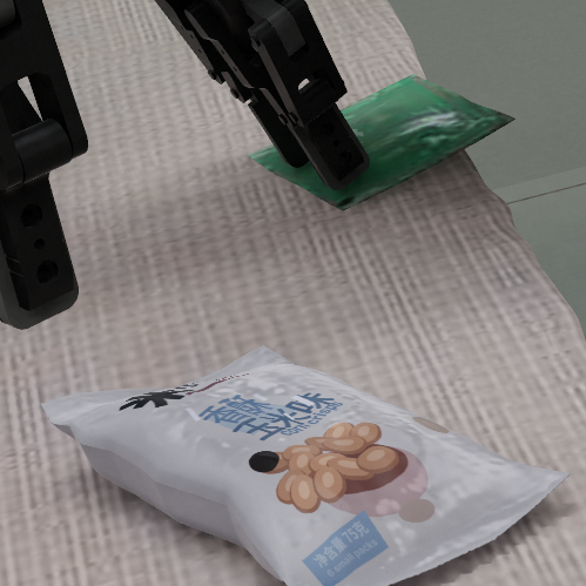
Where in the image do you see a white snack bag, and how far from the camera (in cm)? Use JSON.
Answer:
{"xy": [285, 452], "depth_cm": 94.5}

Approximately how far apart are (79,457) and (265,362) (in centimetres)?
7.9

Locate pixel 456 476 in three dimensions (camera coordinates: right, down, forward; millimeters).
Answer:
(54, 61, 940)

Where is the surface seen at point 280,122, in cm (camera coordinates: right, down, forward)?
(-0.6, -7.6, 126.3)

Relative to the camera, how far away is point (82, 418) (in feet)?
3.33

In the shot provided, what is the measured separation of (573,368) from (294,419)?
12.0 centimetres

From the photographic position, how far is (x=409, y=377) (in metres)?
1.06

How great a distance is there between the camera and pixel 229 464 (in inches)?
37.37

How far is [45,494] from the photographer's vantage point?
1.03 metres

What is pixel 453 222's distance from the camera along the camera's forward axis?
3.881 feet

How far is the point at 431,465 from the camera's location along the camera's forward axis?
37.09 inches

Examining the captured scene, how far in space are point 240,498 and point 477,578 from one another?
0.279ft

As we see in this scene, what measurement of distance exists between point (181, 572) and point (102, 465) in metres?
0.07

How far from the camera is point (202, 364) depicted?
1.11 meters

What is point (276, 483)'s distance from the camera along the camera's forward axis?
3.064ft

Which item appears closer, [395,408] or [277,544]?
[277,544]
